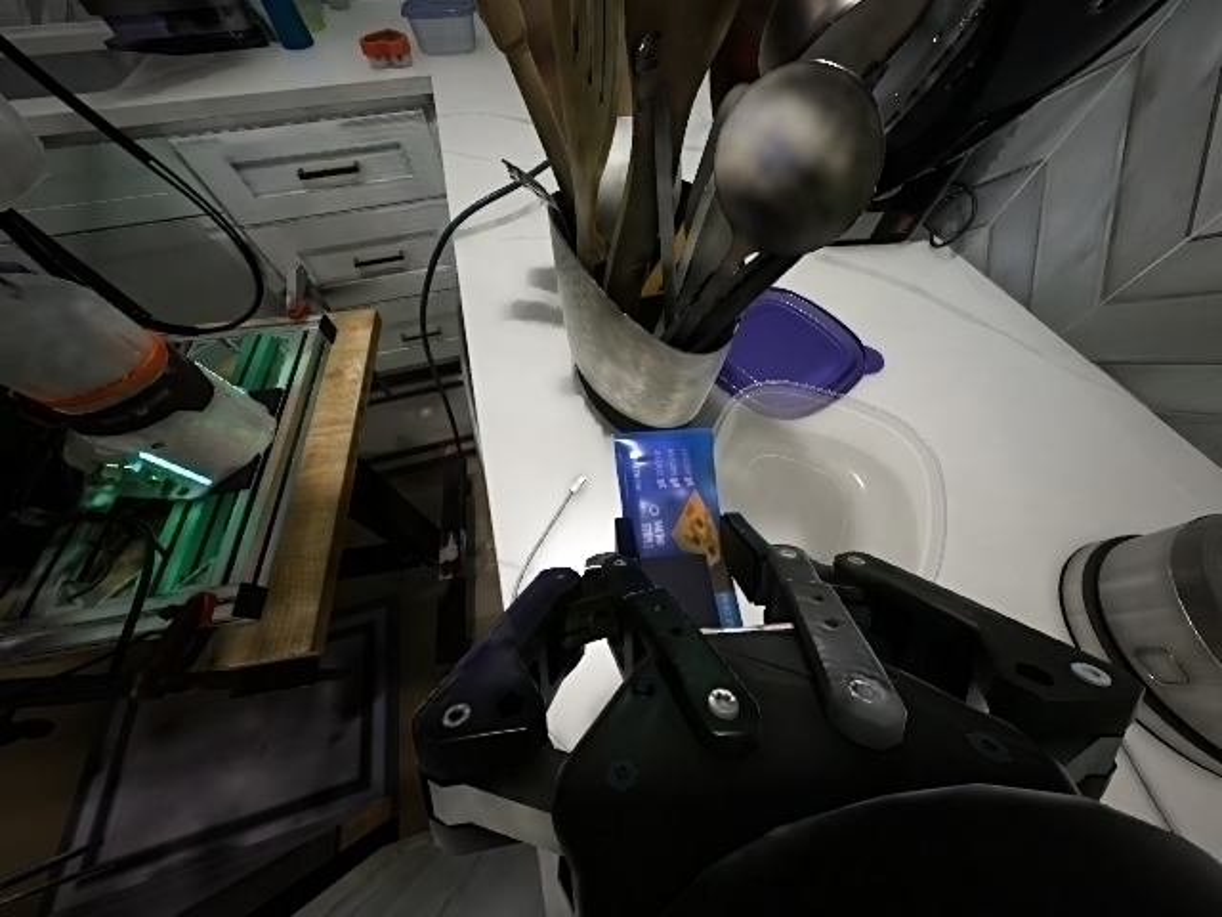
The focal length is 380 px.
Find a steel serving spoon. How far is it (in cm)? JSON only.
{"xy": [816, 146], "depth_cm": 14.0}
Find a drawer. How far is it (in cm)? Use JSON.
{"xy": [283, 172], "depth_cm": 89.9}
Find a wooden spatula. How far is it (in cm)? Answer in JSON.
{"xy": [686, 52], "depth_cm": 16.5}
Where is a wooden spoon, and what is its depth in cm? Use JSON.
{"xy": [589, 21], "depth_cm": 13.9}
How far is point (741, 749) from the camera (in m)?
0.060
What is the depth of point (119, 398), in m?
0.392
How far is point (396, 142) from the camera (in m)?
0.910
